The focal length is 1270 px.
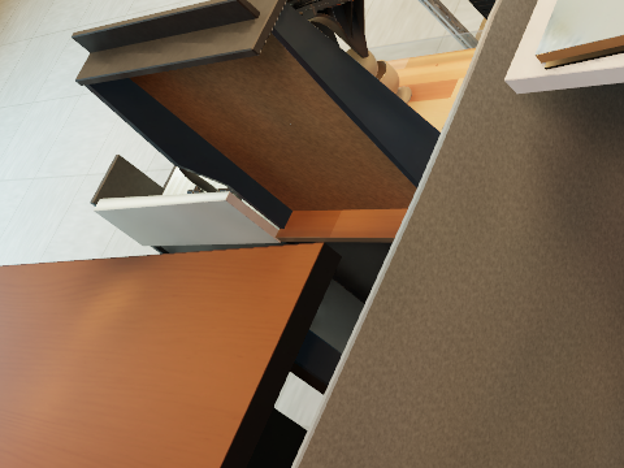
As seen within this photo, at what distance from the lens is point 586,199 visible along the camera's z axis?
4.722 feet

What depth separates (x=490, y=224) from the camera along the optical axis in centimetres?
133.6

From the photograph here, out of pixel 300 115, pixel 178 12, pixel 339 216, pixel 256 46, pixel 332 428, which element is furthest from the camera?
pixel 339 216

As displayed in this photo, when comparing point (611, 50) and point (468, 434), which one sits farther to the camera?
point (468, 434)

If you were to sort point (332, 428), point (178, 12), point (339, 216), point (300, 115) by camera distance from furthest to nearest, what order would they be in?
point (339, 216) → point (300, 115) → point (178, 12) → point (332, 428)

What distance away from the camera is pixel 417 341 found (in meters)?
1.269

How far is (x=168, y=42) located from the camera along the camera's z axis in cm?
142.4

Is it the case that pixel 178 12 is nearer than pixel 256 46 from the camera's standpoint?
No

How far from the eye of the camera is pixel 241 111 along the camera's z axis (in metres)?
1.530

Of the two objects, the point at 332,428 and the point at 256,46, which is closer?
the point at 332,428

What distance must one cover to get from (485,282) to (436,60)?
480mm

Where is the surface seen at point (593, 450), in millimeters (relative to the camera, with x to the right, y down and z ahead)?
(322, 247, 1453)

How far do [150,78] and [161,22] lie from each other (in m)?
0.162

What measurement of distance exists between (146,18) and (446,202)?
15.78 inches

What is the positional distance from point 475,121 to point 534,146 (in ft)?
0.322

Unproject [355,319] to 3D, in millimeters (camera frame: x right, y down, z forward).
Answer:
(67, 130, 1948)

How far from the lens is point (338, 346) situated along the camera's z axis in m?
2.117

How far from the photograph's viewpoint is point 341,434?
1.205 m

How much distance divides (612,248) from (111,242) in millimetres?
1974

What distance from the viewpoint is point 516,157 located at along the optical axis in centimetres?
136.1

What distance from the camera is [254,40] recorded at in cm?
128.6

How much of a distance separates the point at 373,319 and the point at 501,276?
18.8 cm

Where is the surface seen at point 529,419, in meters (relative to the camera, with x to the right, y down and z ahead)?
(0.236, 0.201, 1.381)
